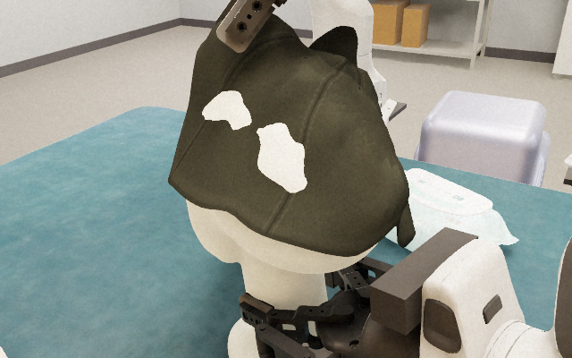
Question: Can you tell me which is farther away, the point at [234, 0] or the dark baseball cap at [339, 206]?
Answer: The point at [234, 0].

Question: The point at [415, 174] — depth (cm)? Roughly is fine.
Answer: 69 centimeters.

Question: How far into the scene is the point at [314, 47], counting from the camera (cm)? Roughly is fine.
Answer: 44 centimeters.

Question: How much more remote from the camera is the point at [359, 330] than the point at [529, 340] (cm)? Roughly is fine.
Answer: 7 centimeters.

Question: Is the point at [344, 41] nearer to the point the photo was taken from than the point at [253, 138]? Return a boolean.
Answer: False

Question: Tell me the distance between the dark baseball cap at [339, 206] and the point at [314, 47]. In cm, please. Roughly is fine.
Answer: 18 centimeters.

Question: Tell me the distance between the point at [344, 41] and the point at [359, 330]. In cm, please. Roughly is fine.
Answer: 23 centimeters.

Question: Can you measure the point at [415, 174] to the point at [234, 0] (cm)? Roughly is fine.
Answer: 38 centimeters.

